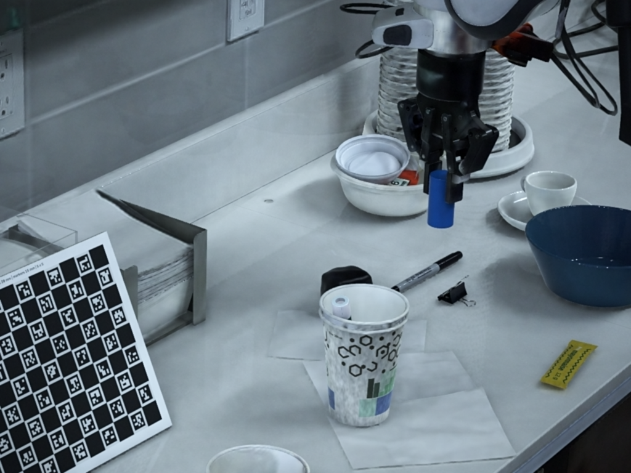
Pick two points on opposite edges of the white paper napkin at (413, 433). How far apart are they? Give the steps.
True span: about 16.5 cm
Edge pixels: (341, 445), (498, 420)
Span in pixels = sqrt((498 - 341)^2 + (445 - 420)^2) = 159 px
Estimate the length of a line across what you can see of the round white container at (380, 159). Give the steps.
True span: about 9.2 cm
Edge pixels: (337, 149), (406, 166)
Span in pixels = sqrt((406 - 337)^2 + (166 - 149)^2) = 71 px
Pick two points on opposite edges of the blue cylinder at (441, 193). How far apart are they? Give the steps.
True span: about 6.5 cm
Edge pixels: (440, 228), (443, 170)
Span in pixels = sqrt((443 - 440)^2 + (228 - 170)^2) = 58 px
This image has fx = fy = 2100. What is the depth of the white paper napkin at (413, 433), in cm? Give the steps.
Distance from the camera = focal length * true span / span in pixels = 2100 * 16.5 / 159 = 217.9 cm
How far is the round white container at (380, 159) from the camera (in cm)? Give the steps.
Distance from the camera = focal length * true span / span in pixels = 2100 * 9.2 / 71 = 272.1 cm
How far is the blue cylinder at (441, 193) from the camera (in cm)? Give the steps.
Distance from the camera = focal length * true span / span in pixels = 2100 * 6.5 / 58 = 235.3 cm
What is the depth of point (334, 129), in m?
2.781
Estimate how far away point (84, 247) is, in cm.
204.0
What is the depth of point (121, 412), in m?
2.044
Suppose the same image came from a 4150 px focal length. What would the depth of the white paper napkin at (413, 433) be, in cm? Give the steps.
Distance from the camera = focal length * true span / span in pixels = 4150 * 16.5 / 159 = 430.7 cm
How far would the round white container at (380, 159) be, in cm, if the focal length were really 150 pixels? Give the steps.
Distance from the camera = focal length * true span / span in pixels = 150 * 9.2 / 71 = 19.4 cm
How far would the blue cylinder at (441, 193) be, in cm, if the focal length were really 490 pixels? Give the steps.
Distance from the camera = focal length * true span / span in pixels = 490 * 6.5 / 58 = 54.9 cm
